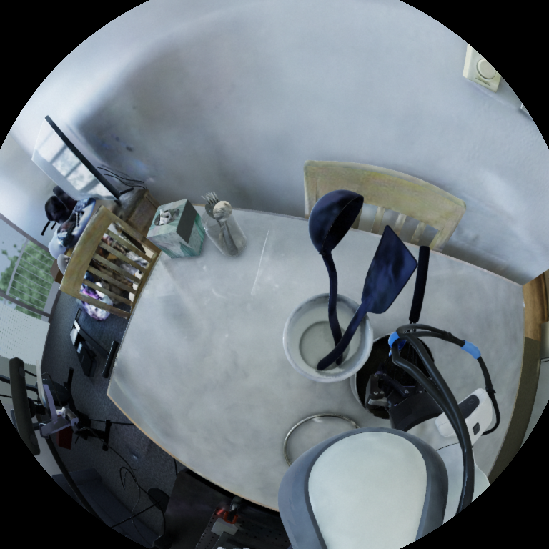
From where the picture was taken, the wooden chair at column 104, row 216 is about 69cm away.
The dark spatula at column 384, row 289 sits 20cm from the camera.
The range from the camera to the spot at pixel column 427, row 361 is 9cm.
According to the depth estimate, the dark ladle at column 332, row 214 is 18cm from the camera.
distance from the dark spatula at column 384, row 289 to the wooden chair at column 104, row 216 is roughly 105cm
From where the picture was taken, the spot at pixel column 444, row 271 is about 41cm away.
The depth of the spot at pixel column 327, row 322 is 43cm.
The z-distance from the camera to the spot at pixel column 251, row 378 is 42cm.
